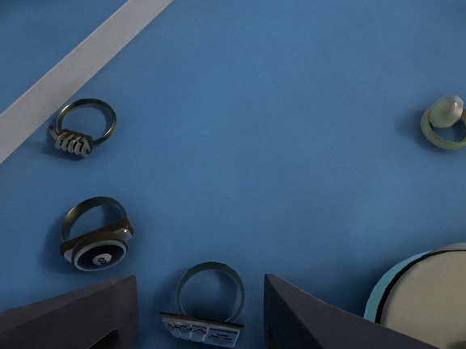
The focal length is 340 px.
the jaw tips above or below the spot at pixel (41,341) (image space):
above
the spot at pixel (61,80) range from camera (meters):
0.12
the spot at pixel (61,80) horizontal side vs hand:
left
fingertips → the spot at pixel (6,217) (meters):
0.07
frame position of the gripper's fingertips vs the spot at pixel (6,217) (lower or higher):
lower
